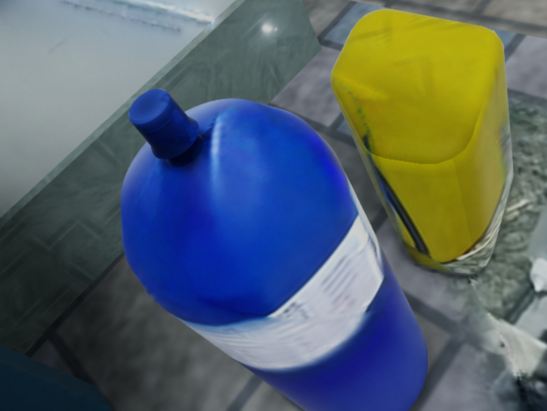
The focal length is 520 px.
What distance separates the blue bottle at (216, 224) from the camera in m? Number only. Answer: 0.202
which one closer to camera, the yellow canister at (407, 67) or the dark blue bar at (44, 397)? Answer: yellow canister
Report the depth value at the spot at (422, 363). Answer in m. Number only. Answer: 0.379
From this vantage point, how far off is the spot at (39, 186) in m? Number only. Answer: 0.512
